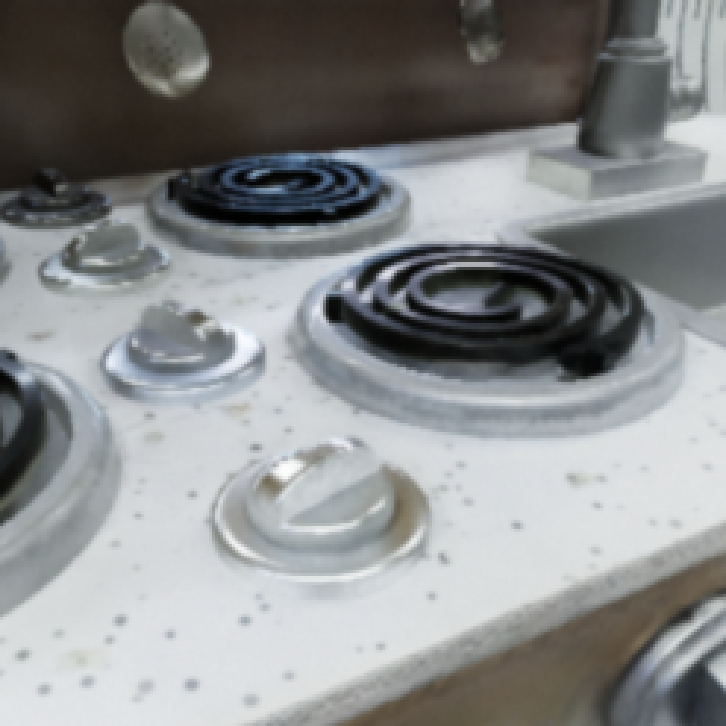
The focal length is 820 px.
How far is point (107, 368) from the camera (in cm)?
26.0
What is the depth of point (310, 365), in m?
0.267
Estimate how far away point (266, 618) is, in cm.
17.4
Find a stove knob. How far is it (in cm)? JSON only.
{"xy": [333, 471], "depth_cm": 19.1}
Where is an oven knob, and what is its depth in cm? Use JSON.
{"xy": [715, 689], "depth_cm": 20.9}
